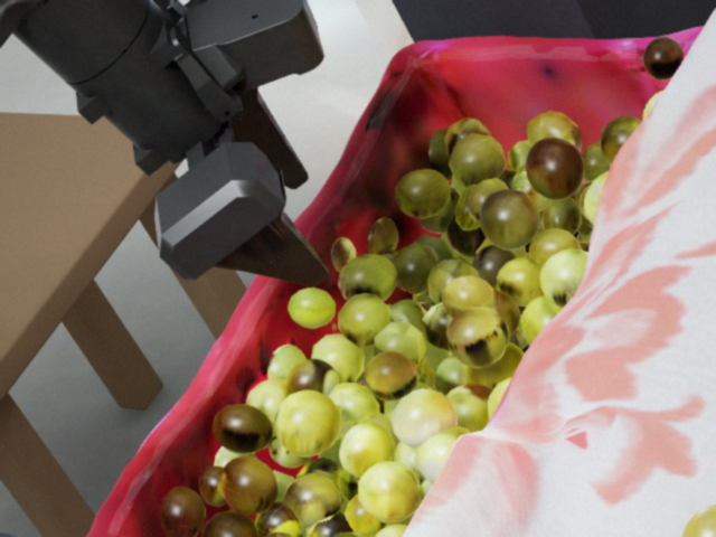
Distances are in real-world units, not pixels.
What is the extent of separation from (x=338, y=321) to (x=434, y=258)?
76 millimetres

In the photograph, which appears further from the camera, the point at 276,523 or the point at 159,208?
the point at 276,523

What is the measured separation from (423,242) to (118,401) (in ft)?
1.752

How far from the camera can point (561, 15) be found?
1.674 m

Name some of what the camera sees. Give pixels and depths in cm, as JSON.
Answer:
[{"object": "round fruit", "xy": [471, 338], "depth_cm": 146.6}]

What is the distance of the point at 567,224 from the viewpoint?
1.560 meters

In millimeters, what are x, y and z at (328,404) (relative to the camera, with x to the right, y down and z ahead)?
(-16, 71, 1482)

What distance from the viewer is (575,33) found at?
1.679 m

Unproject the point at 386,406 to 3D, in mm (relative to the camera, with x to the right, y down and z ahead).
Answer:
(15, 74, 1509)

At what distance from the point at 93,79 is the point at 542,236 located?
0.303m

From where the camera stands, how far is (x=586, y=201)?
59.28 inches

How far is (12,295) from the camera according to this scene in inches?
70.22

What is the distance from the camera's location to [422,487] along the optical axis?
1456 mm

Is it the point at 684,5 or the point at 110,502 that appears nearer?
the point at 110,502

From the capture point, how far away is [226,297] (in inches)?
75.24

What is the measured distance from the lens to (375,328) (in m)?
1.529

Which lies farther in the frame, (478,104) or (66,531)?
(66,531)

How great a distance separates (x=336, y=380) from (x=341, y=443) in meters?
0.048
